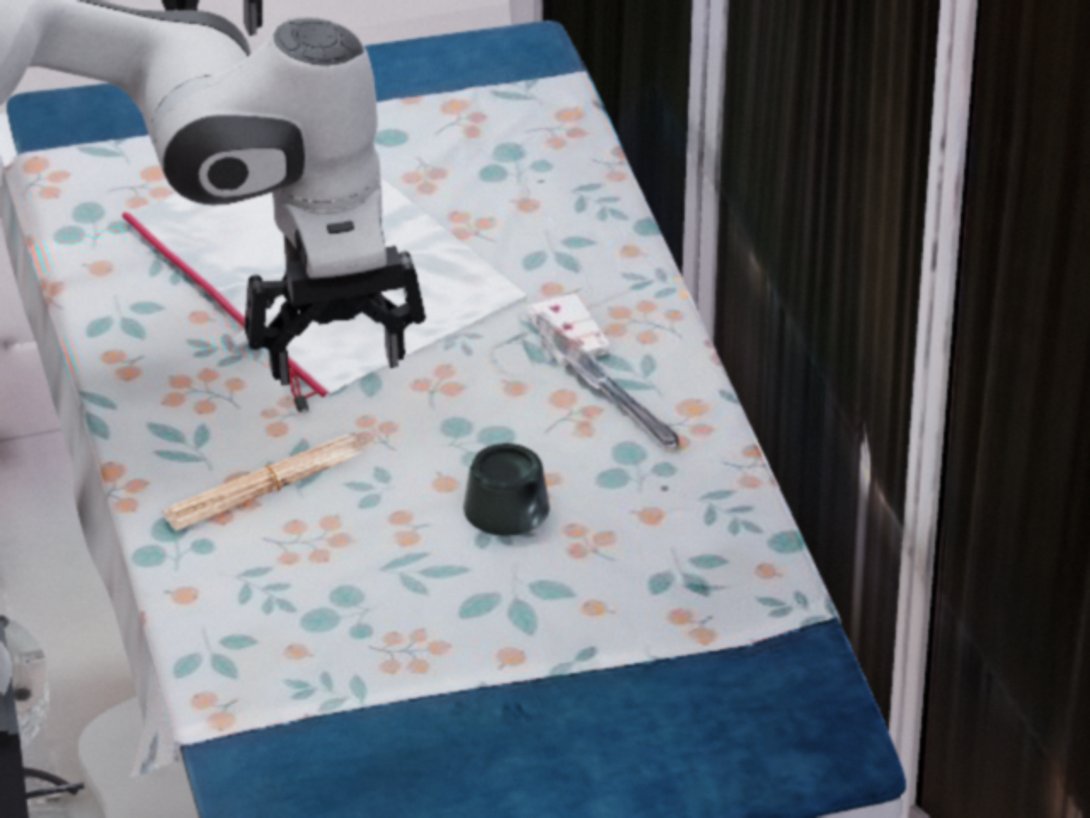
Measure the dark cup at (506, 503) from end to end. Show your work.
Actual size ≈ 8.5 cm
Edges: (506, 443), (506, 536)
Size in the image = 536 − 443 = 93 px
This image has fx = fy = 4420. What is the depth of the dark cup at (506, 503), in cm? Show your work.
Depth = focal length × actual size / size in the image = 4420 × 8.5 / 93 = 404.0 cm
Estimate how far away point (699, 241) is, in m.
4.798
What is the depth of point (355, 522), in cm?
394.6
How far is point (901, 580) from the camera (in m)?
4.432
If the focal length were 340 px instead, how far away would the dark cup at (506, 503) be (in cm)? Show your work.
Depth = focal length × actual size / size in the image = 340 × 8.5 / 93 = 31.1 cm
